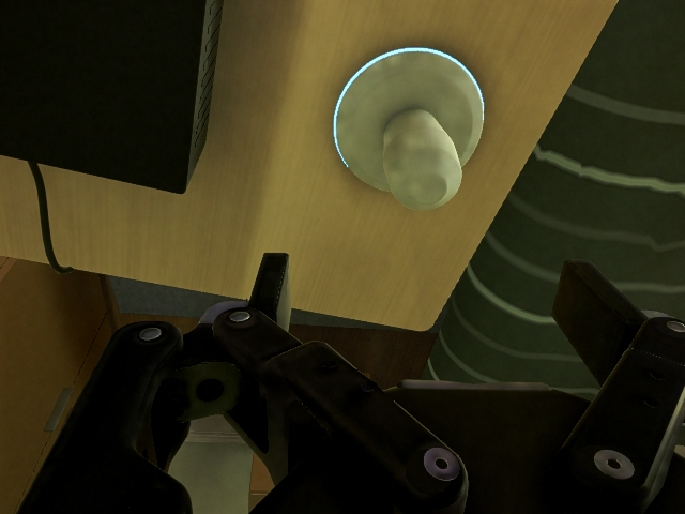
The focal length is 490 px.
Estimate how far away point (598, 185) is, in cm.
111.8
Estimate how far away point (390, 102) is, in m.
0.385
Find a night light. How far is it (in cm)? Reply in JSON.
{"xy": [430, 134], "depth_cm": 34.1}
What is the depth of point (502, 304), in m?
1.402
